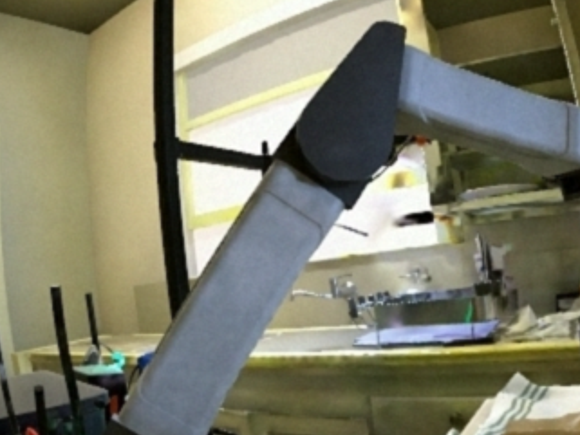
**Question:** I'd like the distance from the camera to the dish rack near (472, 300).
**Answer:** About 108.9 cm.

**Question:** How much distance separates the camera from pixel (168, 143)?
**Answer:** About 67.7 cm.

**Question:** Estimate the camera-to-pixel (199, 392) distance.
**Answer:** About 29.3 cm.

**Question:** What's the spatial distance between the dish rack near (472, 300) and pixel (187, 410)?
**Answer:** About 94.4 cm.

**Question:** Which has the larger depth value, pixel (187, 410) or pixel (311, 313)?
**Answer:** Pixel (311, 313).

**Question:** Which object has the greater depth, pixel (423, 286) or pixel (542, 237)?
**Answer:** Pixel (423, 286).

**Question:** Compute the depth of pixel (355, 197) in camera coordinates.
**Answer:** About 31.7 cm.

